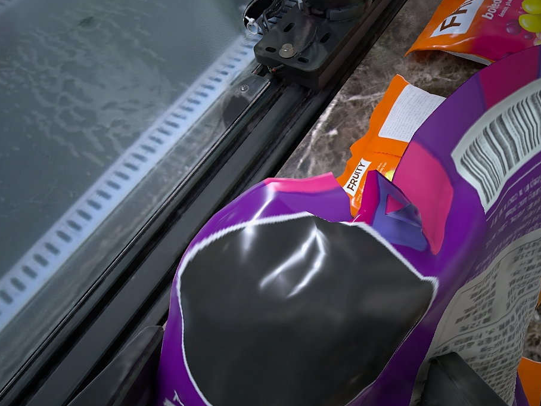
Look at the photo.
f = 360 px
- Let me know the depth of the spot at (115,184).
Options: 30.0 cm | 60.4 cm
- 30.0 cm
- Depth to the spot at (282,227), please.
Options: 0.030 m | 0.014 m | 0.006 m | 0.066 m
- 0.066 m
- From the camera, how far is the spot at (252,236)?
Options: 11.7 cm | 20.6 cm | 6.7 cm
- 6.7 cm
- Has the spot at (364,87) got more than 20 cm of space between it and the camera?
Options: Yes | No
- Yes
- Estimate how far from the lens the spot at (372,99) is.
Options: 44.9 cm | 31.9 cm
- 31.9 cm
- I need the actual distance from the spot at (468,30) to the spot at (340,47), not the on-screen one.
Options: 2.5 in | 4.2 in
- 4.2 in
